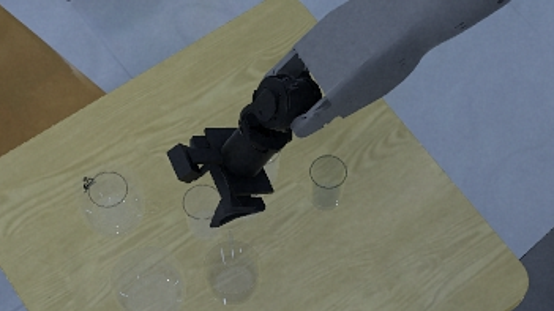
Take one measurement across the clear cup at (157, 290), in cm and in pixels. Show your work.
Actual size: about 10.6 cm
Opposite edges: (117, 262), (181, 308)
Size in the image = sqrt((181 - 117)^2 + (308 - 262)^2) = 79 px
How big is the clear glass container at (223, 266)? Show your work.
Actual size: about 8.7 cm
Opposite edges: (210, 249), (255, 295)
Size in the image = sqrt((255 - 210)^2 + (295 - 249)^2) = 64 px
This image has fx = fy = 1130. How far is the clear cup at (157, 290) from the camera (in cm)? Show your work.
Depth = focal length * actual size / size in the image = 1130 * 10.6 / 79 = 151.6 cm
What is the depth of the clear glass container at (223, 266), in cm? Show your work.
Depth = focal length * actual size / size in the image = 1130 * 8.7 / 64 = 153.6 cm
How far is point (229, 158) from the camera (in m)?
1.434
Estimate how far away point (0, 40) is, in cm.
212.8
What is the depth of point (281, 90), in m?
1.338
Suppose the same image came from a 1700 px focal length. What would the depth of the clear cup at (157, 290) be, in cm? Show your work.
Depth = focal length * actual size / size in the image = 1700 * 10.6 / 79 = 228.1 cm
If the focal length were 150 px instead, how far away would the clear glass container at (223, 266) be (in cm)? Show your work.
Depth = focal length * actual size / size in the image = 150 * 8.7 / 64 = 20.4 cm
